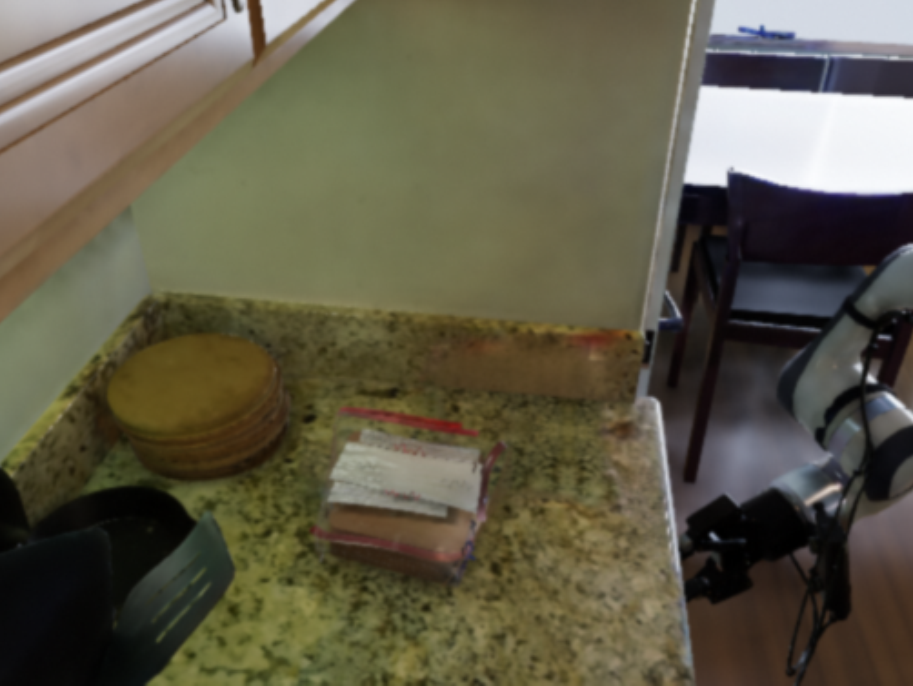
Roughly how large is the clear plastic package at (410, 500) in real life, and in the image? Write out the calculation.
Actual size ≈ 16.9 cm
Endpoints: (323, 482), (490, 517)
Size in pixels = √((490 − 323)² + (517 − 482)²) = 171 px
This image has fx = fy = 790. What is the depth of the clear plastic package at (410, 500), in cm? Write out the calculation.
Distance = focal length × actual size ÷ size in pixels = 790 × 16.9 ÷ 171 = 78.1 cm
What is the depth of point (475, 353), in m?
0.98
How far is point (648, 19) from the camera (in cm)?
76.3
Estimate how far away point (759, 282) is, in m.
1.99
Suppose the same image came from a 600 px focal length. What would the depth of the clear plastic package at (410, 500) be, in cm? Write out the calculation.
Distance = focal length × actual size ÷ size in pixels = 600 × 16.9 ÷ 171 = 59.3 cm
